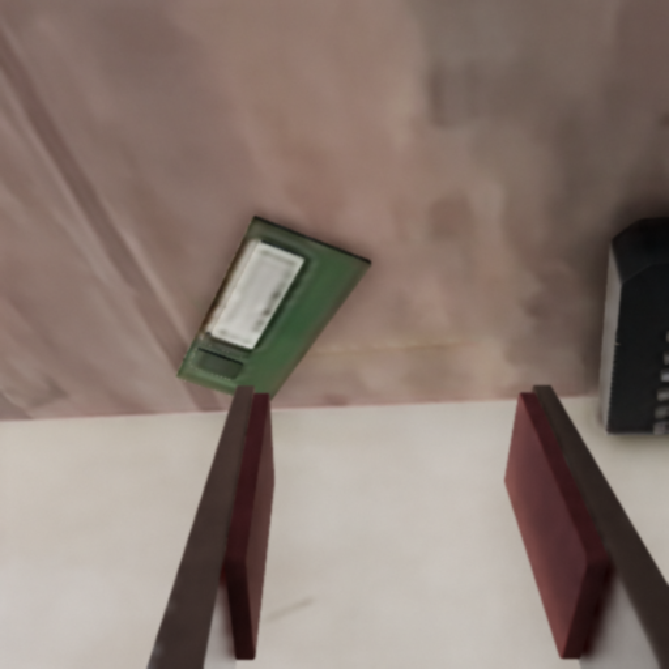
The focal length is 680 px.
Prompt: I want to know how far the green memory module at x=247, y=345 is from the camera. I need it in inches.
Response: about 7.3 in

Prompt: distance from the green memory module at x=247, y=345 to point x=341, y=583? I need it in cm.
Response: about 6.7 cm

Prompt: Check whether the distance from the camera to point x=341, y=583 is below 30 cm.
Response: yes

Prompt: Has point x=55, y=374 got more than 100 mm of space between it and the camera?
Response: yes

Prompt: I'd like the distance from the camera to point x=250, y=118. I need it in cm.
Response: about 13.6 cm

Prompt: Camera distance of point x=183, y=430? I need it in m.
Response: about 0.218 m

